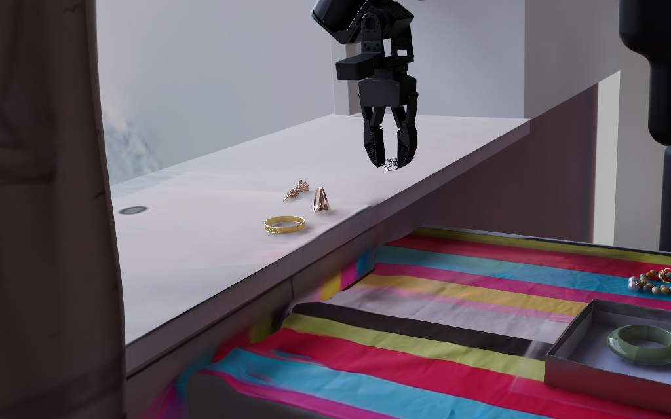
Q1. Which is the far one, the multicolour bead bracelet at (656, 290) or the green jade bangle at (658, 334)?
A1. The multicolour bead bracelet.

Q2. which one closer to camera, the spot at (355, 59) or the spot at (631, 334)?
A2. The spot at (631, 334).

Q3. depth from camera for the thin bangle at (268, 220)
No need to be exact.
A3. 122 centimetres.

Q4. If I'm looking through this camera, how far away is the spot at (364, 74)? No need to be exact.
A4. 121 centimetres.

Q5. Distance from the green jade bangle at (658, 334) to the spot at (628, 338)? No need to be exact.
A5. 3 centimetres.

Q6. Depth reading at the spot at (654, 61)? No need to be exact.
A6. 128 centimetres.

